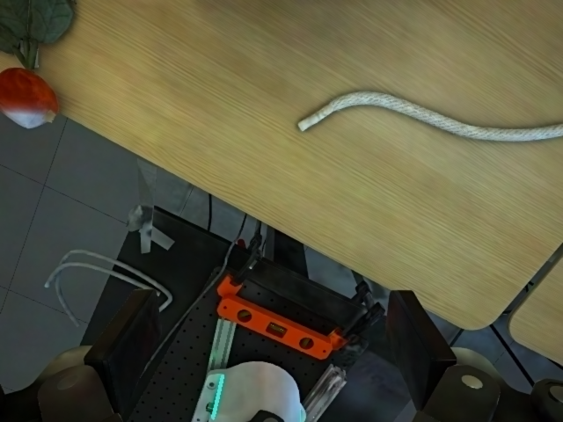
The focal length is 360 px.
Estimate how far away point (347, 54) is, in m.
0.527
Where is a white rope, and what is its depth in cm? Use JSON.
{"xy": [503, 136], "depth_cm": 54.6}
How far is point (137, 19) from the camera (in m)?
0.513
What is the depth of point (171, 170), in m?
0.578
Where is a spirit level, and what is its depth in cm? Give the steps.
Pixel: (290, 338)
Opposite edges: (220, 302), (331, 351)
Size in pixels = sqrt((331 - 220)^2 + (351 - 302)^2) = 121 px
True size ≈ 20.3 cm
Distance = focal length * true size / size in pixels = 360 * 20.3 / 121 = 60.4 cm
